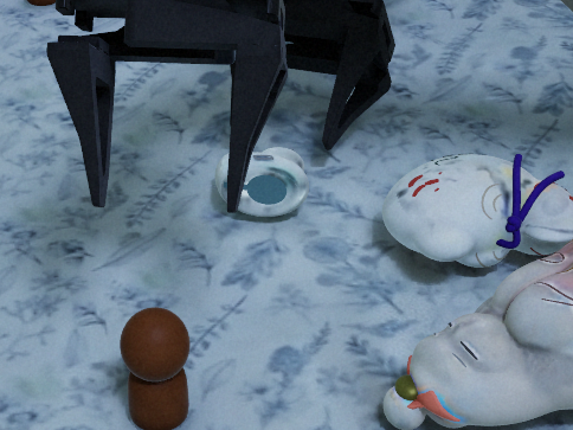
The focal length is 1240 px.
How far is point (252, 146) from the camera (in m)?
0.589
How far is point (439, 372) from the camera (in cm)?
61.4
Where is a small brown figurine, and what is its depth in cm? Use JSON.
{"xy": [160, 335], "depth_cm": 61.3}
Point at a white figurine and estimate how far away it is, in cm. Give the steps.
Location: (489, 220)
Edges: (491, 156), (491, 265)
Size in pixels = 265 − 156 = 109 px
Physical size ≈ 6.9 cm
Depth = focal length × physical size / size in pixels = 1240 × 6.9 / 109 = 78.5 cm
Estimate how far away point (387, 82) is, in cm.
86.9
